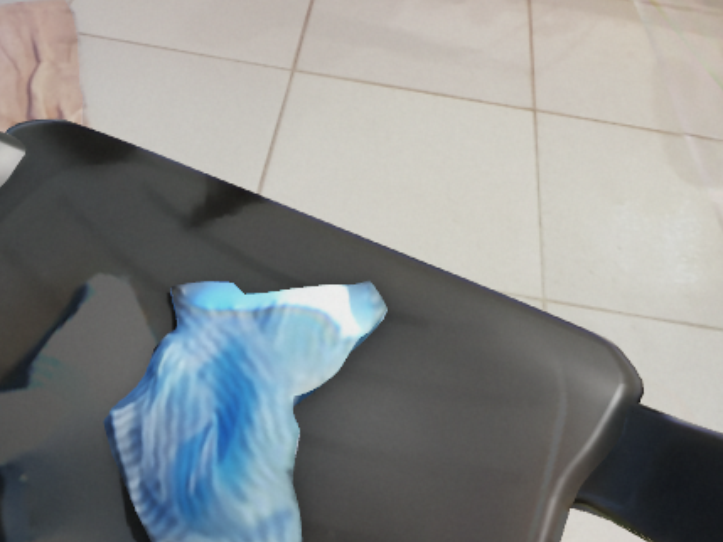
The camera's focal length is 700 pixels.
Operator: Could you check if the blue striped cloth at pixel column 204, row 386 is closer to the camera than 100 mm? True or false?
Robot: False.
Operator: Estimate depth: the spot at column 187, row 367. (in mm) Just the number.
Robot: 344
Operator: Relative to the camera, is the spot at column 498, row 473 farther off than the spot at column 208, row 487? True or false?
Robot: True.
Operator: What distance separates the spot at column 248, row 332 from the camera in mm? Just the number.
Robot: 364
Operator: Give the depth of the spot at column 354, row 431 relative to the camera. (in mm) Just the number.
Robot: 367
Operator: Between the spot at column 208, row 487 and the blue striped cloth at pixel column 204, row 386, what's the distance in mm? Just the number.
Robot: 51
